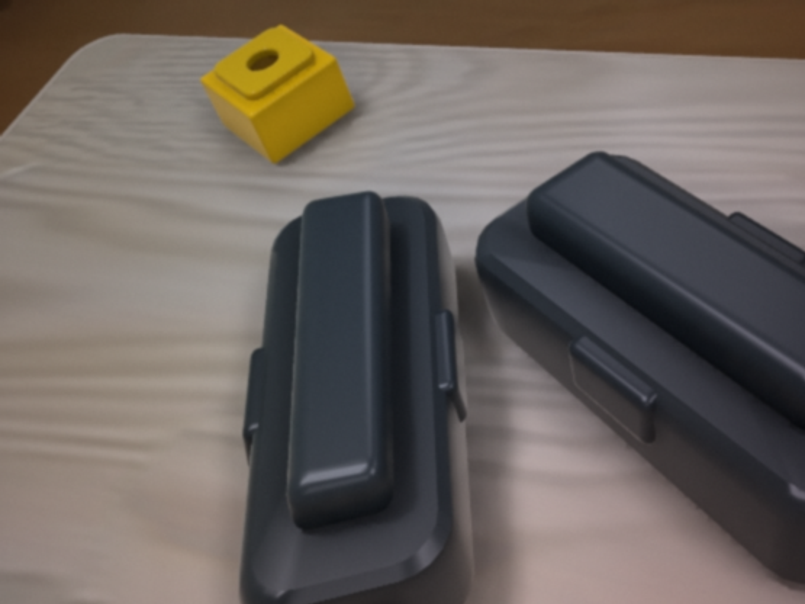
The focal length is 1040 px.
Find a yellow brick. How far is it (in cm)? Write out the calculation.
Pixel: (261, 108)
Endpoints: (245, 43), (312, 137)
Size in pixels = sqrt((312 - 245)^2 + (137 - 43)^2) = 115 px
Real size: about 3.5 cm
Distance = focal length * real size / size in pixels = 1040 * 3.5 / 115 = 31.7 cm
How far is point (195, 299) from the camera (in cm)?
28.6
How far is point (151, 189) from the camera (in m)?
0.323
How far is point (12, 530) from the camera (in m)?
0.251
